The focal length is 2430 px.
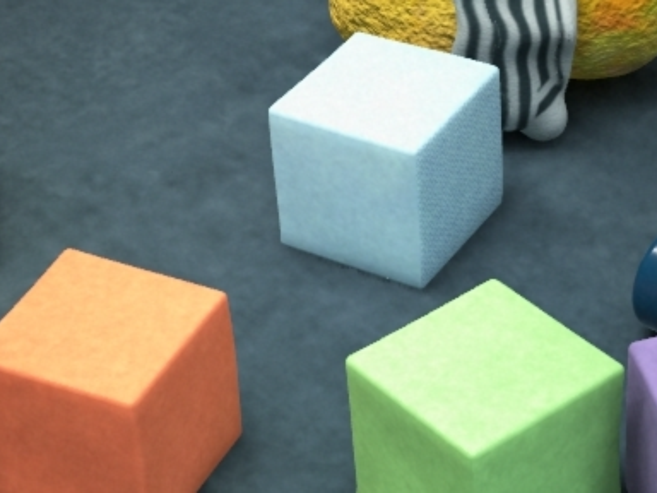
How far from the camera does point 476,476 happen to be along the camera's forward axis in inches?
32.24

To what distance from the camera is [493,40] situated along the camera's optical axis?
3.392ft

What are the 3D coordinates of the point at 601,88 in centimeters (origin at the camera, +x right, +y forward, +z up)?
(12.5, 111.0, 7.2)

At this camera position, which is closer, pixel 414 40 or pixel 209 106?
pixel 414 40

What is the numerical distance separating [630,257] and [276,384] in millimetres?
162

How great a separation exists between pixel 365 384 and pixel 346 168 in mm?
151

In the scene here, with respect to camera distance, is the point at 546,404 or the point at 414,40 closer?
the point at 546,404

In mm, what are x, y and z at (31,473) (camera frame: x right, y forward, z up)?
(-109, 892, -83)

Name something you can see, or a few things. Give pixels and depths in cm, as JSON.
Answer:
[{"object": "orange cube", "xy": [120, 367], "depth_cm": 85.9}, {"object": "light blue cube", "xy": [358, 139], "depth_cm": 96.8}]

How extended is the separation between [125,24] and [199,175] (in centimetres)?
13.7

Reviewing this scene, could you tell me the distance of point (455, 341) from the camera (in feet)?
2.820

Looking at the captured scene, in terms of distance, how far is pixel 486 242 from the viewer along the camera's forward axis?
102.2cm

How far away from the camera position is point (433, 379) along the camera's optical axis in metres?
0.844

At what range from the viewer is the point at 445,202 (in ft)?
3.250

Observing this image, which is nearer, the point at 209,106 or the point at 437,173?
the point at 437,173

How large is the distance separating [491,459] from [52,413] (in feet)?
0.527

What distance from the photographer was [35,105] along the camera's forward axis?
1.127 metres

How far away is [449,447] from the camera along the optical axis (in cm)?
82.2
